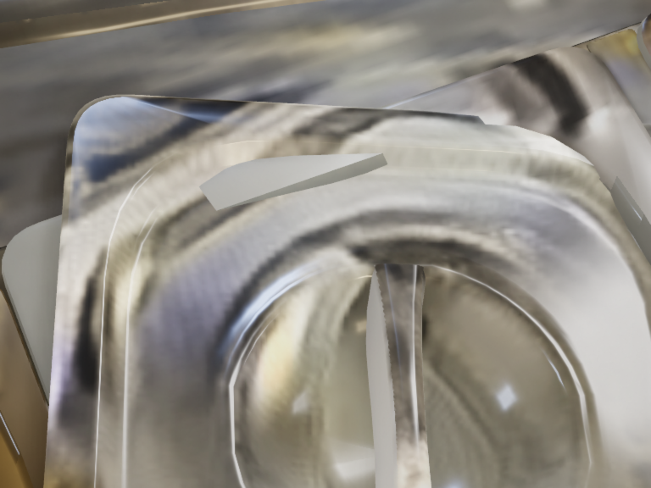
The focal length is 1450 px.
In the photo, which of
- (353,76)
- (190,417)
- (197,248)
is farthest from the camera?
(353,76)

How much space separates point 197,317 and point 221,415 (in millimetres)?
25

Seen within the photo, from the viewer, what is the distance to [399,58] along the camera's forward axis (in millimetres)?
367

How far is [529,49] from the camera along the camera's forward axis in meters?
0.37

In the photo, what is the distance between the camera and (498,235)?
34.6 centimetres

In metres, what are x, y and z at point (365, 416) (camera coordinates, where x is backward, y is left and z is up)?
(-0.336, -0.009, -0.040)

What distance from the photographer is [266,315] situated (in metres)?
0.33

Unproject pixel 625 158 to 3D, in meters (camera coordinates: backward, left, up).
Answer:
(-0.353, -0.073, 0.021)

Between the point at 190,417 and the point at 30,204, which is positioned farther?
the point at 30,204

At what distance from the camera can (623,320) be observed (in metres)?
0.34

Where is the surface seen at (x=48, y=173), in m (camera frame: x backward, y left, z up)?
(-0.345, 0.066, 0.017)

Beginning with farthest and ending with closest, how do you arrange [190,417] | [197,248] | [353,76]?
[353,76] → [197,248] → [190,417]

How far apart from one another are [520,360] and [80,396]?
101mm

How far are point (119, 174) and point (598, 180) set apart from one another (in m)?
0.12

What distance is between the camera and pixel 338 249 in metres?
0.34

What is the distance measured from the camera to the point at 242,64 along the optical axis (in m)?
0.36

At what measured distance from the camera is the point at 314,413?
33.2 cm

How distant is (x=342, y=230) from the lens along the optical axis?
0.34 meters

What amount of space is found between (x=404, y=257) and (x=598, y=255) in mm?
47

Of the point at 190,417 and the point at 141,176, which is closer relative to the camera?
the point at 190,417

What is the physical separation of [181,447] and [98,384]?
0.02 m

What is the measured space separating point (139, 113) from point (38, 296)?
0.163 feet

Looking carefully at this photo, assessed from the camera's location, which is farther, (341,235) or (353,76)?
(353,76)
